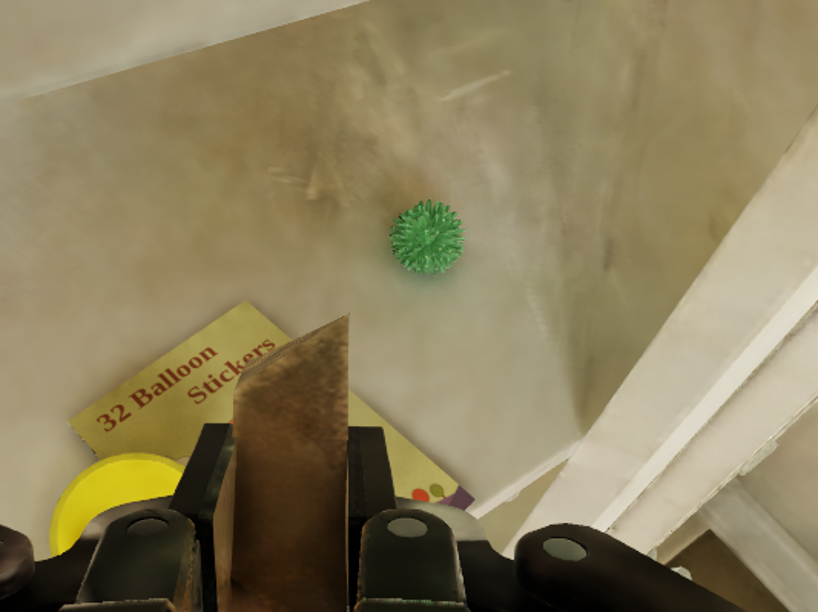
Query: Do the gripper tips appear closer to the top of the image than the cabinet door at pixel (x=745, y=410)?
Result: no
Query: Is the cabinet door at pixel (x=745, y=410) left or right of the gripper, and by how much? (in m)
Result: right: 0.183
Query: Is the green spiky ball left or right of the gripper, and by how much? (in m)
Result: right: 0.055
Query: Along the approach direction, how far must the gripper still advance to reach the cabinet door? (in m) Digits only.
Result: 0.181
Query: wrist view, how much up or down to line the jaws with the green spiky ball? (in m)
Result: up: 0.012
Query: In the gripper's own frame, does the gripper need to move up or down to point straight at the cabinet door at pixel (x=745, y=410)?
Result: down
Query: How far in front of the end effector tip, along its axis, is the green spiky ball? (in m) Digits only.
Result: 0.254
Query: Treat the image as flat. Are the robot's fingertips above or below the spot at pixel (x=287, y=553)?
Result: above
